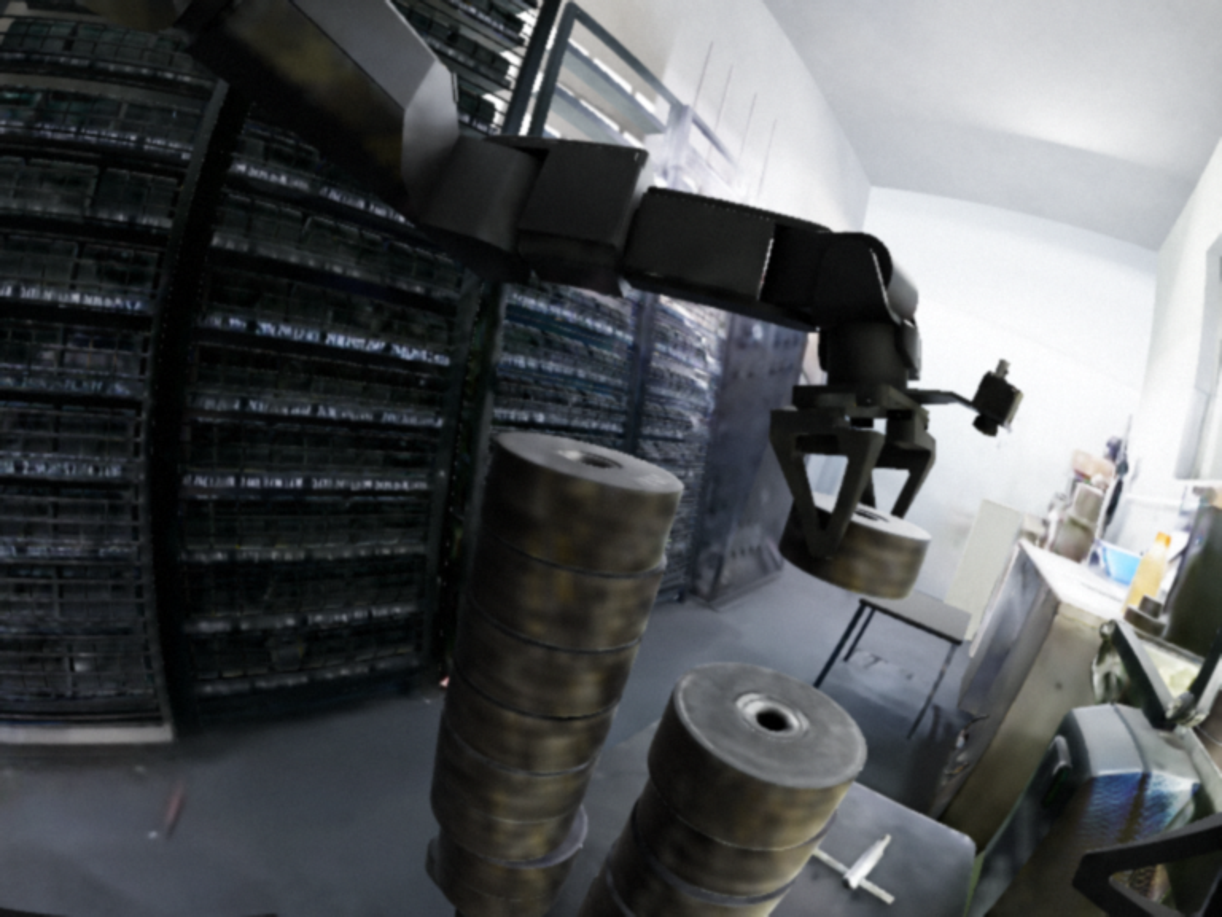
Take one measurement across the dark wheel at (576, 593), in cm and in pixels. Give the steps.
Real span ~ 9.1 cm
Opposite edges: (469, 573), (652, 608)
Span in the image = sqrt((652 - 469)**2 + (608 - 573)**2) = 186 px
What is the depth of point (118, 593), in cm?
66.4
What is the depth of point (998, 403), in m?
0.252
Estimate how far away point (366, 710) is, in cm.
112.3
